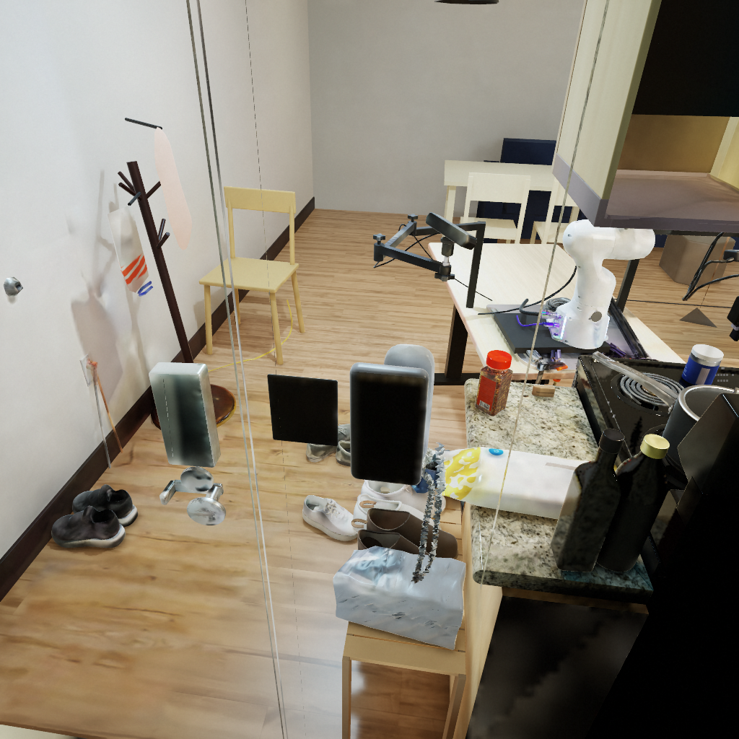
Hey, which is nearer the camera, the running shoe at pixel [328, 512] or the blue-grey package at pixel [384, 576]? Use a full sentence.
Of the running shoe at pixel [328, 512] and the blue-grey package at pixel [384, 576], the lower depth value goes to the blue-grey package.
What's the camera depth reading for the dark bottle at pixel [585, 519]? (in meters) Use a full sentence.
The dark bottle at pixel [585, 519] lies at roughly 0.81 m from the camera.
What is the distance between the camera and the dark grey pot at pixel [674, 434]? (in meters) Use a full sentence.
The depth at the dark grey pot at pixel [674, 434] is 1.01 m.
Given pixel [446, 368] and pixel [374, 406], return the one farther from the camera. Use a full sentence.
Comparing pixel [374, 406] and pixel [446, 368], the more distant object is pixel [446, 368].
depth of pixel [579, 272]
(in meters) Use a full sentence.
From where the picture was taken, pixel [579, 272] is about 1.60 m away.
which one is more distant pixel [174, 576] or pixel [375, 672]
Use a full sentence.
Between pixel [174, 576] and pixel [375, 672], the object deeper in the scene is pixel [174, 576].
